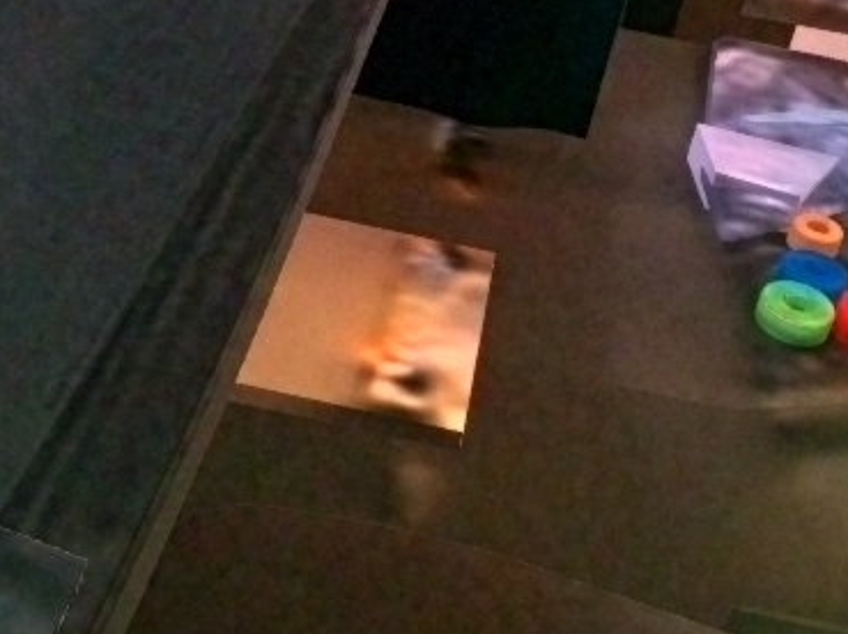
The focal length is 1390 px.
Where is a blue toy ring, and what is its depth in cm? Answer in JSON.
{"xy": [823, 276], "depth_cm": 72.5}
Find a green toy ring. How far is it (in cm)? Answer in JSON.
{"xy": [805, 315], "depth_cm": 69.2}
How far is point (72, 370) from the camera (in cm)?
27.2
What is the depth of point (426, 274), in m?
0.677
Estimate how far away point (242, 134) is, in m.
0.362
